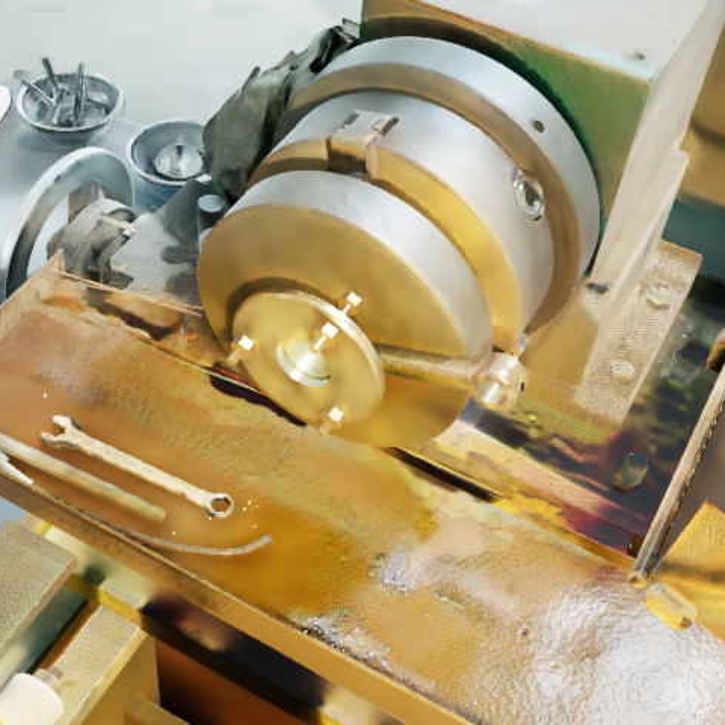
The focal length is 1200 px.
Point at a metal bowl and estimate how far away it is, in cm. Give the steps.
Position in the image: (52, 101)
Opposite edges: (22, 79), (110, 126)
Span in pixels = √((110 − 22)² + (126 − 79)²) = 100 px
Real span ≈ 17.0 cm
Distance = focal length × real span ÷ span in pixels = 1200 × 17.0 ÷ 100 = 204.0 cm
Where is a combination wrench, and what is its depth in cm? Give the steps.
Position in the image: (204, 497)
Opposite edges: (63, 433), (233, 508)
Span in pixels = √((233 − 63)² + (508 − 433)²) = 186 px
Real span ≈ 11.6 cm
Distance = focal length × real span ÷ span in pixels = 1200 × 11.6 ÷ 186 = 74.8 cm
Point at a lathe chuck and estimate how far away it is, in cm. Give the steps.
Position in the image: (417, 227)
Opposite edges: (298, 418), (517, 74)
Span in pixels = √((517 − 298)² + (418 − 74)²) = 408 px
Real span ≈ 19.2 cm
Distance = focal length × real span ÷ span in pixels = 1200 × 19.2 ÷ 408 = 56.5 cm
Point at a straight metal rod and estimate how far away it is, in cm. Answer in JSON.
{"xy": [71, 478], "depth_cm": 70.6}
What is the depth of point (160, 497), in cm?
71.1
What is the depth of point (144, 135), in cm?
208.6
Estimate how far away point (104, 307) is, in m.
0.81
